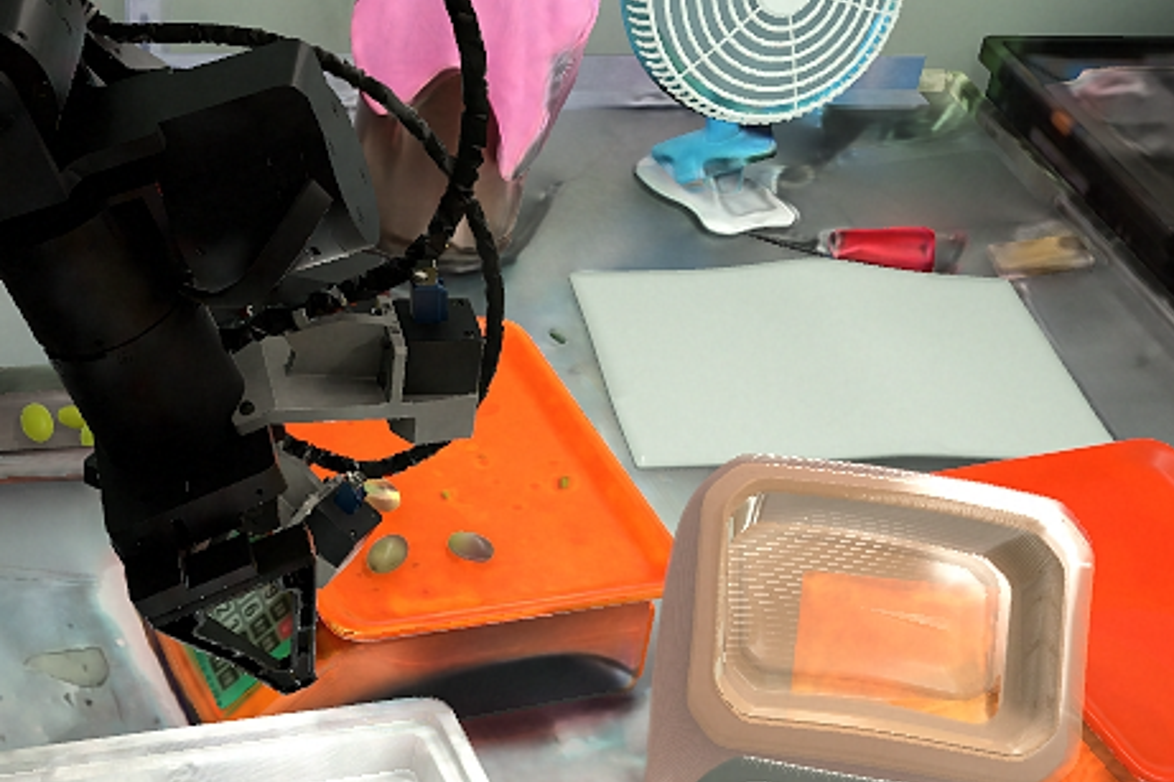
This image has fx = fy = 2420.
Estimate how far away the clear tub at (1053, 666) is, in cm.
124.4
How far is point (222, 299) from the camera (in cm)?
81.9
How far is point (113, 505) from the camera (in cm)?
85.1
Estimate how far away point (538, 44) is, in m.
1.812
